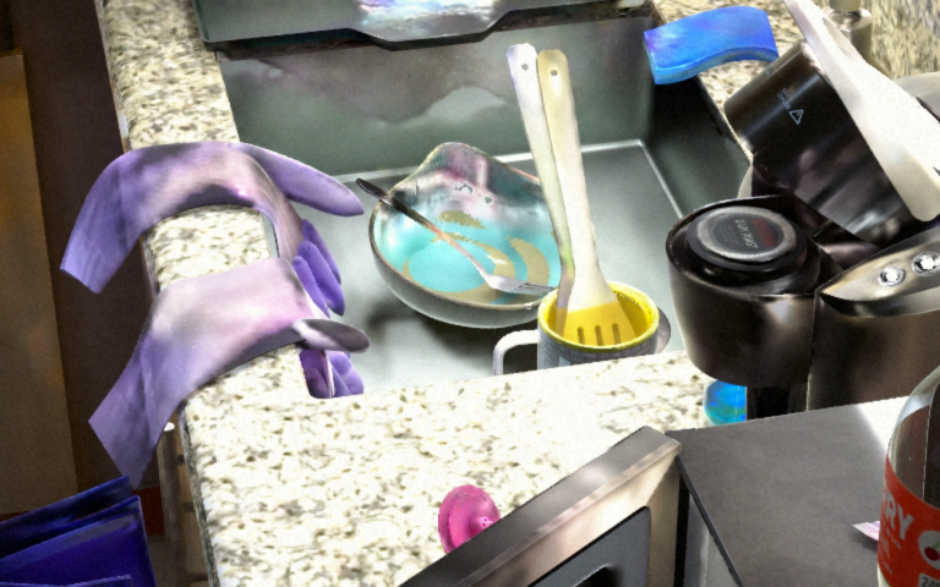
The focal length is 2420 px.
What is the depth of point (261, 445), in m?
1.583
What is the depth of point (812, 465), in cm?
110.6
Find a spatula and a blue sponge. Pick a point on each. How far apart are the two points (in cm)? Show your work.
Spatula: pixel (540, 157), depth ≈ 185.5 cm
Blue sponge: pixel (710, 43), depth ≈ 200.0 cm
Gap in the image plane ≈ 17.8 cm
Depth gap = 200.0 - 185.5 = 14.5 cm
Total distance = sqrt(gap in the image plane^2 + depth gap^2) = sqrt(17.8^2 + 14.5^2) = 23.0 cm
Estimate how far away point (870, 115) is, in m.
1.204
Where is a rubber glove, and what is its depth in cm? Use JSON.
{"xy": [142, 187], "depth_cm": 183.4}
